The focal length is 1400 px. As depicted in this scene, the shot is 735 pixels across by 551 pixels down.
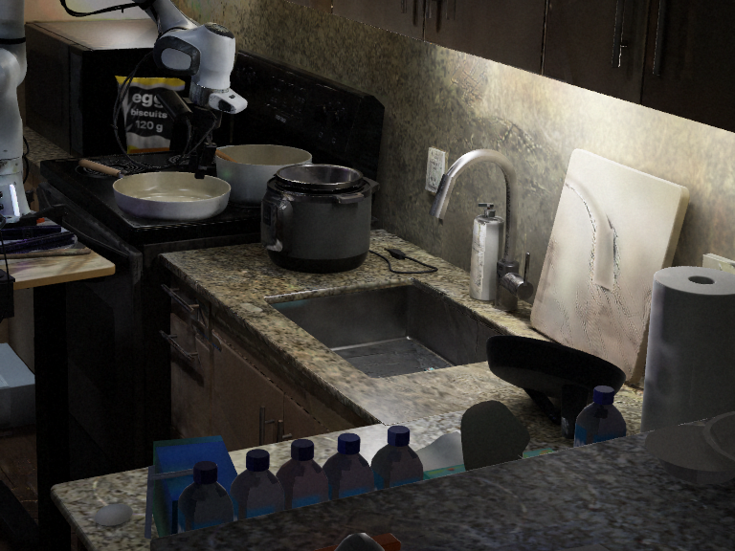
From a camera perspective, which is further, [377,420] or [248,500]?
[377,420]

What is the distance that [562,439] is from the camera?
2363 millimetres

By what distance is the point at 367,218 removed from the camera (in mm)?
3222

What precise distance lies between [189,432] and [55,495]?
4.057 feet

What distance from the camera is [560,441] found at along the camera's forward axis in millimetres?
2356

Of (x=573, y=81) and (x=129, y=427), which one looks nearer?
(x=573, y=81)

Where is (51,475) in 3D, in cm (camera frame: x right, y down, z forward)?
(-75.1, 47.6, 332.0)

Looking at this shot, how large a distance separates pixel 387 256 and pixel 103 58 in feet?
3.976

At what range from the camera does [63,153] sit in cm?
428.4

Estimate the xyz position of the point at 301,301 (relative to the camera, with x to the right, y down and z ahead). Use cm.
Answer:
(-14.5, 5.8, 308.5)

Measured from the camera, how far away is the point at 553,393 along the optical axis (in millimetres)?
2457

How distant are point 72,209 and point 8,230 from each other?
47.6 cm

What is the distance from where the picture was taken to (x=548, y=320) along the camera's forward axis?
2.838 m

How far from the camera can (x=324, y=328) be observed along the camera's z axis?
3132 millimetres

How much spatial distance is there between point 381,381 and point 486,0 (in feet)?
2.361

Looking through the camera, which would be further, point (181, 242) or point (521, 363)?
point (181, 242)

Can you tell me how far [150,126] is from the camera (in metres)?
4.084
